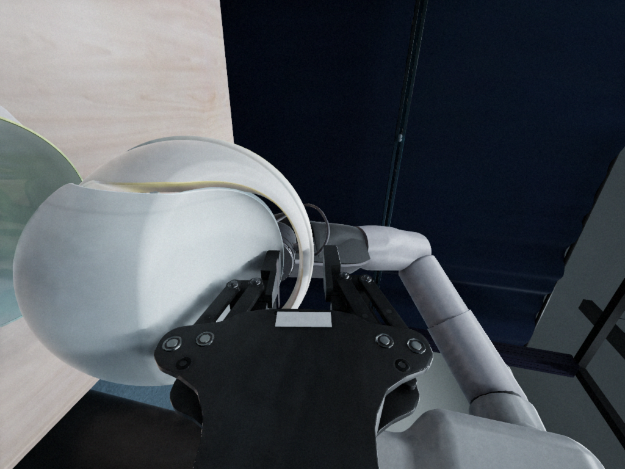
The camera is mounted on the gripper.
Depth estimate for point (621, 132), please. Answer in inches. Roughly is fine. 50 in
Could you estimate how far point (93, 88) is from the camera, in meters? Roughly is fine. 0.35 m
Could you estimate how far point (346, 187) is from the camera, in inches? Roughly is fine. 65 in
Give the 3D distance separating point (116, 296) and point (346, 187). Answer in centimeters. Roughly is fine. 160 cm
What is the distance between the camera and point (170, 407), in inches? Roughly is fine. 62 in
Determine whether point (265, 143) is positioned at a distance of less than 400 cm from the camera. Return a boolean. True
